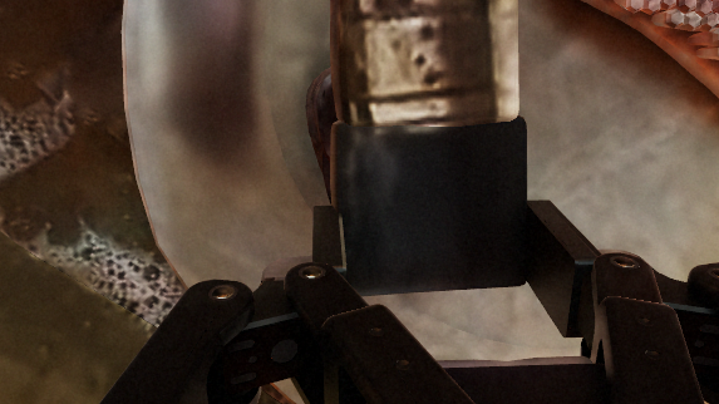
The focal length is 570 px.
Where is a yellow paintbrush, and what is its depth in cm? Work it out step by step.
Location: (420, 126)
Edge pixels: (331, 79), (517, 79)
Size in the image = 517 - 331 = 186 px
Actual size ≈ 5.1 cm
Distance from the camera = focal length × actual size / size in the image = 570 × 5.1 / 186 = 15.6 cm
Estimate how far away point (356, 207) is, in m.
0.160
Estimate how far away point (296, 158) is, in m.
0.286
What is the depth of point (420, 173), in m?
0.160
